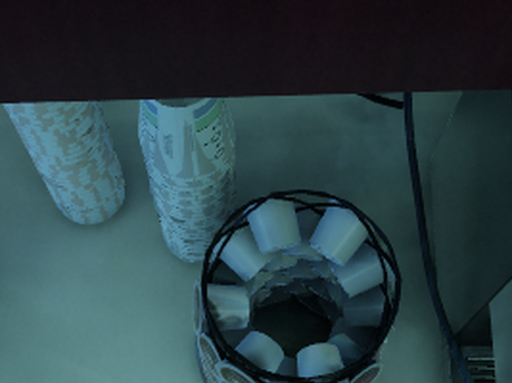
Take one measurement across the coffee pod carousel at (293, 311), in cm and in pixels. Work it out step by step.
True size ≈ 16.1 cm
Opposite edges: (195, 282), (387, 339)
Size in the image = √((387 - 195)² + (339 - 282)²) = 200 px
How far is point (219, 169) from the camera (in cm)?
82.1
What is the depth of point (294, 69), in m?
0.427
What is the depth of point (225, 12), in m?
0.381
